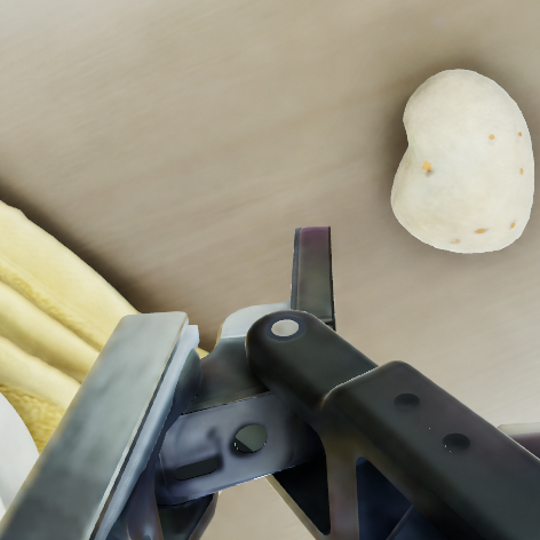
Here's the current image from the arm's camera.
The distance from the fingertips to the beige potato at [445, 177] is 42 millimeters.
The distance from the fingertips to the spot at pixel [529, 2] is 89 millimeters.
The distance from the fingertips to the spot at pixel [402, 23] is 84 millimeters.
